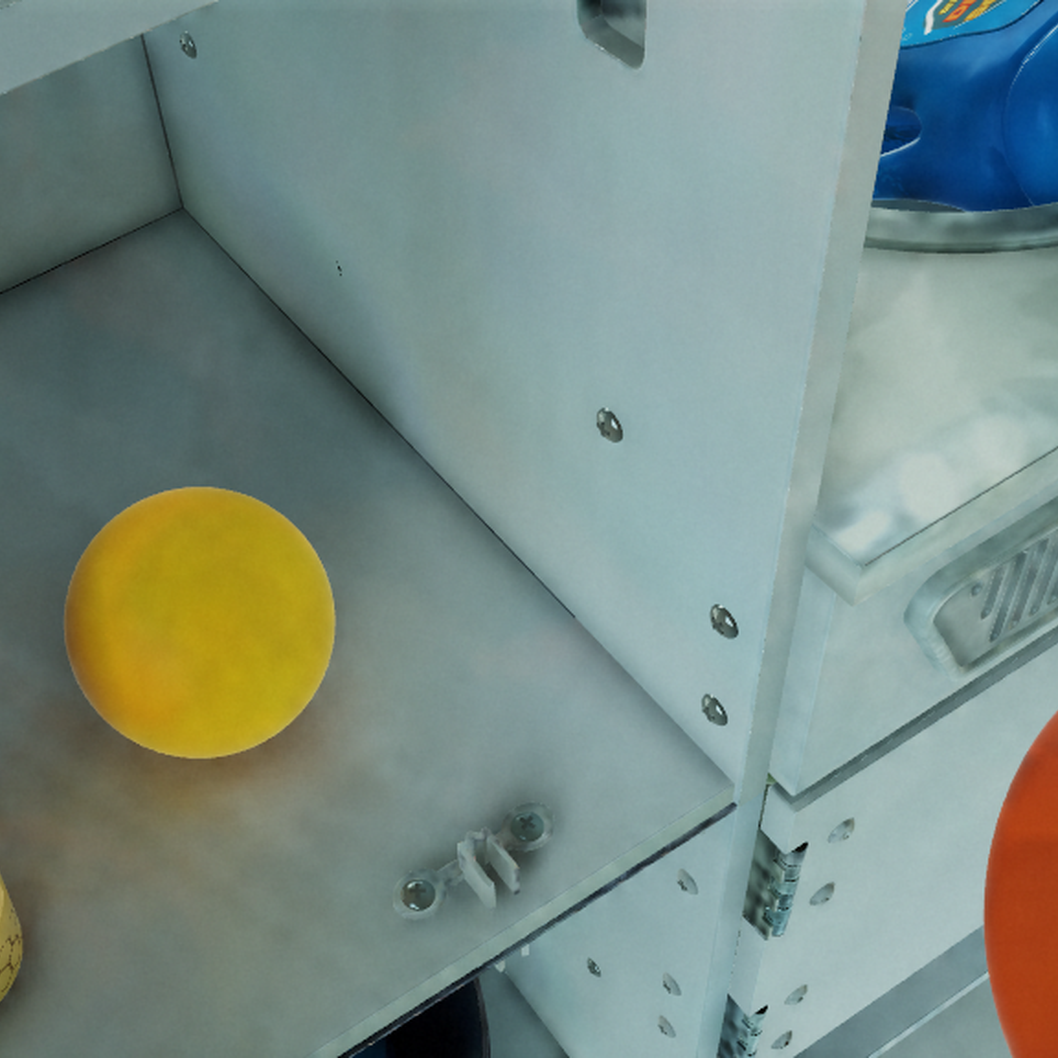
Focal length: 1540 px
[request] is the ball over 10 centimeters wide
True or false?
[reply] False.
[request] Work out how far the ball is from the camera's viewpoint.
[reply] Roughly 33.1 centimeters.
